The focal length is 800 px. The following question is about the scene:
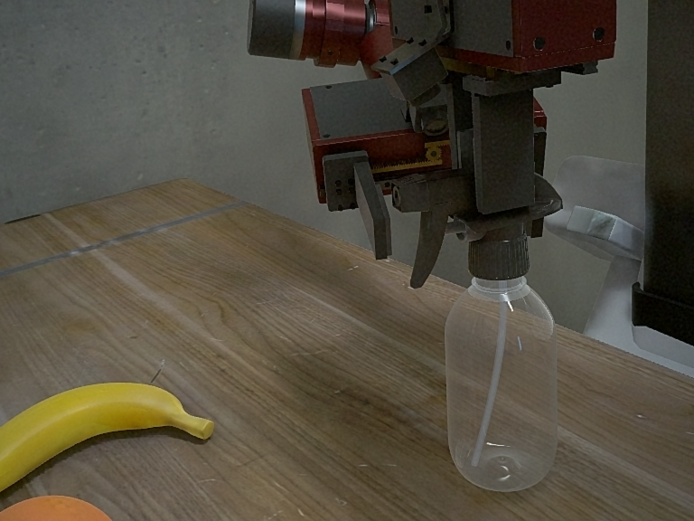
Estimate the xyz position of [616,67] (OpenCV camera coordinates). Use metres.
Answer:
(0.582, -0.416, 1.730)

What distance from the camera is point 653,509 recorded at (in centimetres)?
42.7

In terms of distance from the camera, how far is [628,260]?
0.91 metres

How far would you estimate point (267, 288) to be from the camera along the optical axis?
78.5cm

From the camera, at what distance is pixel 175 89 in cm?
122.0

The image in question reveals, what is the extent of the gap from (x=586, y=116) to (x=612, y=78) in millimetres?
104

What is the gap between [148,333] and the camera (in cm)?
71.8

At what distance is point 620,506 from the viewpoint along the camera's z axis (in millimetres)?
432

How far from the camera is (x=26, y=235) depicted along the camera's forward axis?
1057mm

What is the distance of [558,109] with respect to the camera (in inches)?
65.63

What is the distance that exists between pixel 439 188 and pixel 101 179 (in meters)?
0.90

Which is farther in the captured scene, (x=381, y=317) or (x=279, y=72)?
(x=279, y=72)

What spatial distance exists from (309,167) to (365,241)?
0.620 feet

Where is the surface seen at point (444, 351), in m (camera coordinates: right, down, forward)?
(0.075, 0.070, 0.620)

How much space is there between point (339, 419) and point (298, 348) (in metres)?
0.12

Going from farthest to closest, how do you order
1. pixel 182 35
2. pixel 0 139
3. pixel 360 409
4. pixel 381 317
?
pixel 182 35
pixel 0 139
pixel 381 317
pixel 360 409

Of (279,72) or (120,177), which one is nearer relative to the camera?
(120,177)
